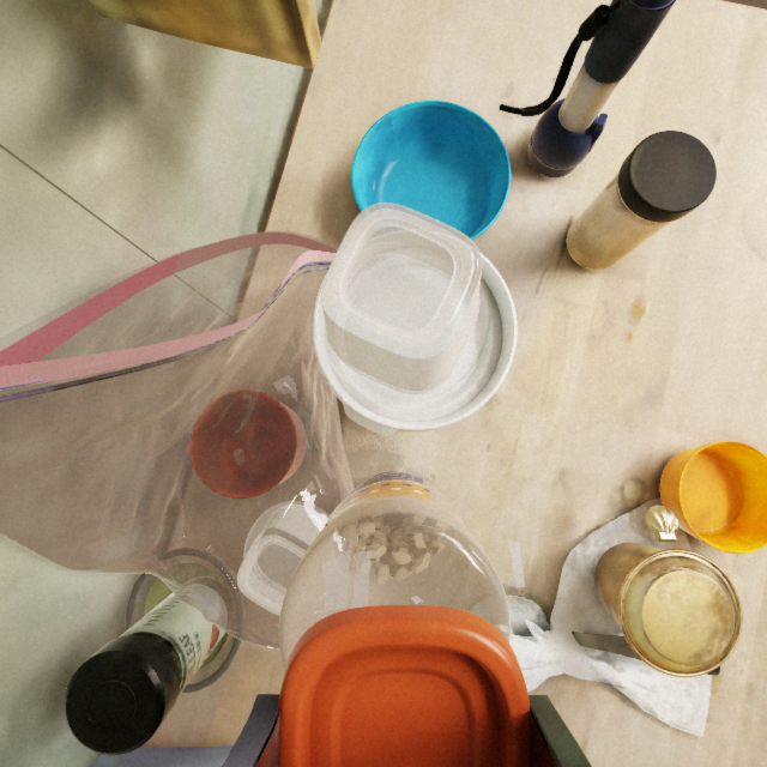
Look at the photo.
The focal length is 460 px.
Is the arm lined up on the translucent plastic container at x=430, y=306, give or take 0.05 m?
no
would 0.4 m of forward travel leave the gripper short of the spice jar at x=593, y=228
no
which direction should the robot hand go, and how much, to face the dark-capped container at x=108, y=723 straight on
left by 0.140 m, down by 0.063 m
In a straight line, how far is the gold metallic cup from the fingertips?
~0.226 m
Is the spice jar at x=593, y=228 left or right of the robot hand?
right
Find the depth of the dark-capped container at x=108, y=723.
~0.224 m
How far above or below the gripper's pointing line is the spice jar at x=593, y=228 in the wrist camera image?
up by 0.218 m
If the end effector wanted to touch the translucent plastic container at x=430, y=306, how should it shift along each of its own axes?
right by 0.010 m, up by 0.121 m, forward by 0.011 m
